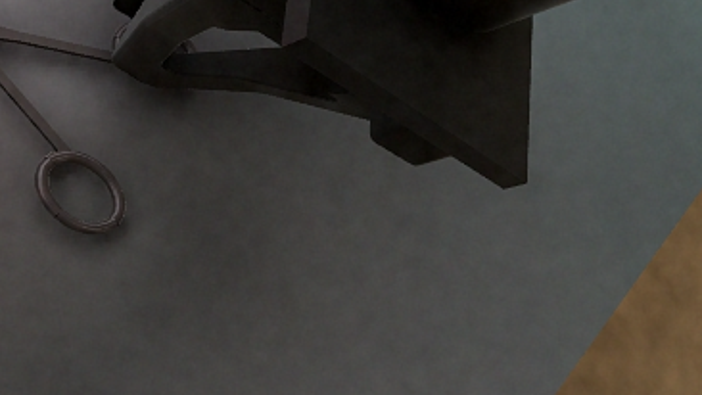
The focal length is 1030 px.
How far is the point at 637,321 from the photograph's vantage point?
1294mm

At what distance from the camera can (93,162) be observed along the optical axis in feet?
0.862

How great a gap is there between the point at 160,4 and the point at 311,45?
66 mm

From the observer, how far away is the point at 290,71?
9.85 inches

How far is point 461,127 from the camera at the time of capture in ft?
0.646

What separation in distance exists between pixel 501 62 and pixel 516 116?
0.011 meters

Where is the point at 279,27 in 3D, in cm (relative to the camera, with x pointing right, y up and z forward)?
(-1.4, 3.3, 20.6)

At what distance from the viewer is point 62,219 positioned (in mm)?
255

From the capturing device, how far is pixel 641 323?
4.252 ft

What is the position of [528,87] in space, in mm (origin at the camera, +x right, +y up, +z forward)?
(38, 23, 219)

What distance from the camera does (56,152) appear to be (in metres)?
0.259

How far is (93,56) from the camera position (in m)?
0.271

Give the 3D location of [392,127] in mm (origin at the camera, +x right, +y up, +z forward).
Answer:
(9, 14, 215)

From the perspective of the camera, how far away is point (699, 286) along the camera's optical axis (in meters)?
1.357
